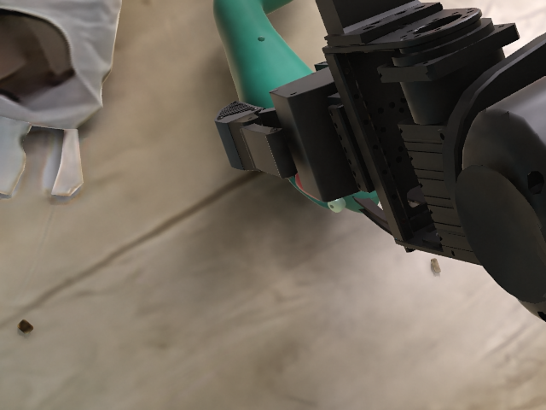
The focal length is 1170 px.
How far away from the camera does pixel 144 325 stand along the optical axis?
2.078 ft

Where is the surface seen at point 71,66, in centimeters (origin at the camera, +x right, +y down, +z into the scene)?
(-12.1, -8.3, 70.1)

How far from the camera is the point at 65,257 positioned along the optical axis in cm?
66.1

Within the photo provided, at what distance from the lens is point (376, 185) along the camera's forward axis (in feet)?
1.720

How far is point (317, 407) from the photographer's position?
60.2cm

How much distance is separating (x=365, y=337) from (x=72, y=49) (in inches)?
9.62

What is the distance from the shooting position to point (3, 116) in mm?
705

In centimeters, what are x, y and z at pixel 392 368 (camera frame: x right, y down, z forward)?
(6.3, 8.5, 61.3)

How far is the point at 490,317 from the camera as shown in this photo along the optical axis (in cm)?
62.8

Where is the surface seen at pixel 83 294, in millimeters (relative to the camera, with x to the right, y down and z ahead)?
(-105, 49, 646)

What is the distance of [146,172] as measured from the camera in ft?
2.275

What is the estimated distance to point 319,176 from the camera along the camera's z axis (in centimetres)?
54.5

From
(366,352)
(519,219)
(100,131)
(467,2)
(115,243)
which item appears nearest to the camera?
(519,219)

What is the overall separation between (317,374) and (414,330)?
2.28 inches

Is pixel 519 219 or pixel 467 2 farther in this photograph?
pixel 467 2

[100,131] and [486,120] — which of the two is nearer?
[486,120]

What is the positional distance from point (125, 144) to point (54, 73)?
60 mm

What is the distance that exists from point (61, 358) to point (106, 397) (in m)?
0.035

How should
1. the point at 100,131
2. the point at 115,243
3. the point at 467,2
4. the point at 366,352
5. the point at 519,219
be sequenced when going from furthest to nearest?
the point at 467,2
the point at 100,131
the point at 115,243
the point at 366,352
the point at 519,219

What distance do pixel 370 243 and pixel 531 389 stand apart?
0.121 meters

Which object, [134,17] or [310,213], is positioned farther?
[134,17]

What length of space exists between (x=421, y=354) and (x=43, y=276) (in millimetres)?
213

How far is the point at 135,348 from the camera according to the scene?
2.053 ft
